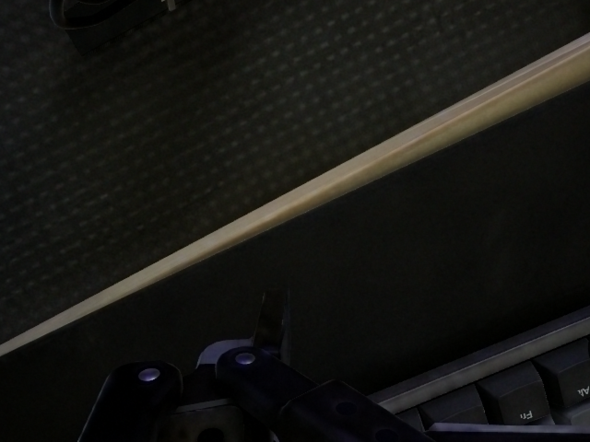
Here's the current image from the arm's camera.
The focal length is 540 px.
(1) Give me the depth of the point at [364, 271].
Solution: Roughly 20.8 cm from the viewpoint.
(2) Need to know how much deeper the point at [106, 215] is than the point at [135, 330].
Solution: Depth difference is 74.6 cm.
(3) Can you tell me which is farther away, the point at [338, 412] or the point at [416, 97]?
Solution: It would be the point at [416, 97].
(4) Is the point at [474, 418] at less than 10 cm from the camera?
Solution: no
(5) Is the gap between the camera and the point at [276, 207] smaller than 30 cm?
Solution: yes
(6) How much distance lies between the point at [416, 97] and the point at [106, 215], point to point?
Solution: Roughly 58.8 cm in a straight line.
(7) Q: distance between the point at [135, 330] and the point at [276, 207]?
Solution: ~7.0 cm
